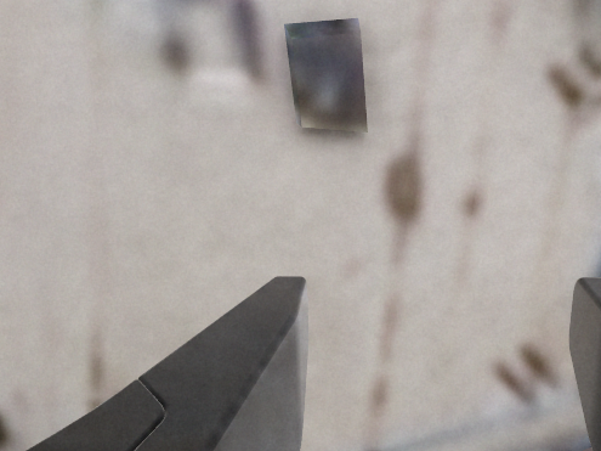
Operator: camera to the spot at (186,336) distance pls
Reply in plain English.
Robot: It's 20 cm away.
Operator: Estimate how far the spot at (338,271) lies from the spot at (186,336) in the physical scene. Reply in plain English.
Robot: Roughly 4 cm.
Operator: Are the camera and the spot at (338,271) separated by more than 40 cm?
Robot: No.
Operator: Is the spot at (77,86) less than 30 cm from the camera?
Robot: Yes.
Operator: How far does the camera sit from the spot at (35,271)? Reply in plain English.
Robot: It's 20 cm away.
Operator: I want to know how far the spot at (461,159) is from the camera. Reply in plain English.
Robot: Approximately 18 cm.
